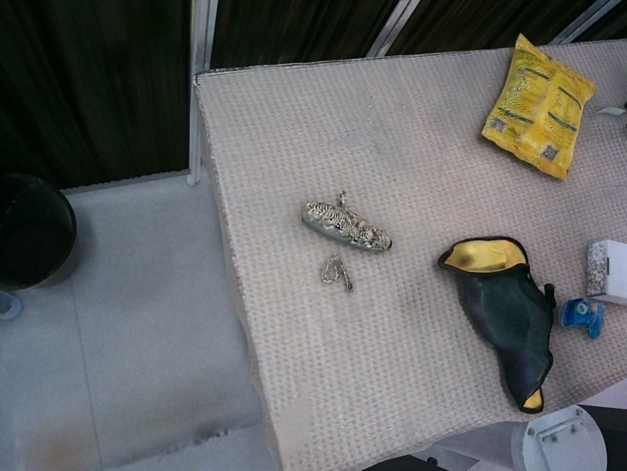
Question: Is the blue snack packet located at (577, 308) out past 0.37 m from the camera? Answer in JSON.
Answer: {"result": true}

Question: Say which is nearer to the lens: the yellow snack bag located at (535, 78) or the surface at (301, 357). Answer in JSON.
Answer: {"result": "surface at (301, 357)"}

Question: I'd like the distance from the camera to the surface at (38, 196). I need it in metres. No need to be exact. Answer in JSON.
Answer: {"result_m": 1.13}

Question: Quick one: the surface at (391, 294) or the surface at (574, 45), which is farther out from the camera? Answer in JSON.
Answer: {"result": "surface at (574, 45)"}

Question: How far does the camera sit from the surface at (518, 379)? I need it in metres. No need to be exact. Answer in JSON.
Answer: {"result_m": 0.65}

